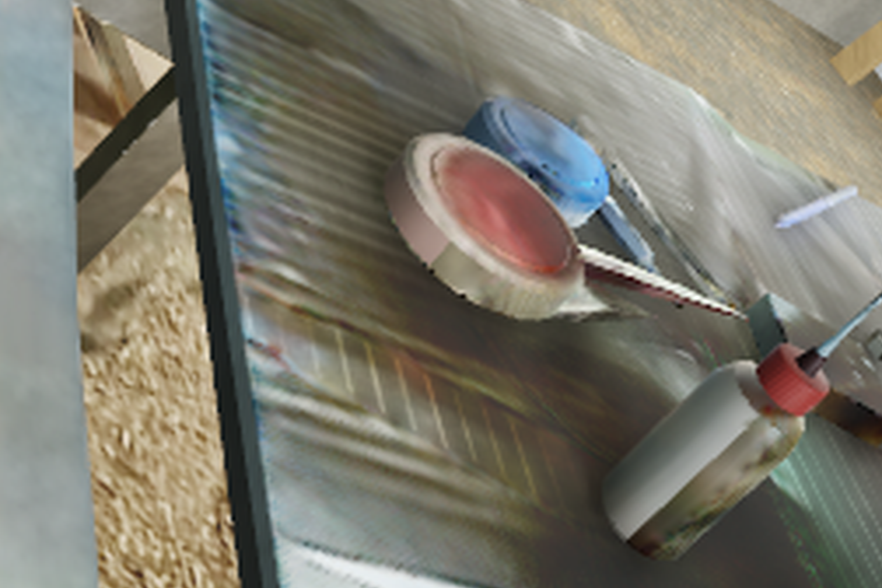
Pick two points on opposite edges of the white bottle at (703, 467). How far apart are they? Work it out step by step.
Physical size ≈ 3.8 cm
Edge pixels: (660, 423), (737, 501)
Size in pixels = √((737 - 660)² + (501 - 423)²) = 110 px
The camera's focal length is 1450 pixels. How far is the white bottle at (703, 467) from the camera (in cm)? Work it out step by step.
Depth = focal length × physical size / size in pixels = 1450 × 3.8 / 110 = 50.1 cm
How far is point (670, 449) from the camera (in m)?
0.516
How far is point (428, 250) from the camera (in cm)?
58.1
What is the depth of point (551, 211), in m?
0.643
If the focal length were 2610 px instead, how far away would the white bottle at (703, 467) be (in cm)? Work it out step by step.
Depth = focal length × physical size / size in pixels = 2610 × 3.8 / 110 = 90.2 cm
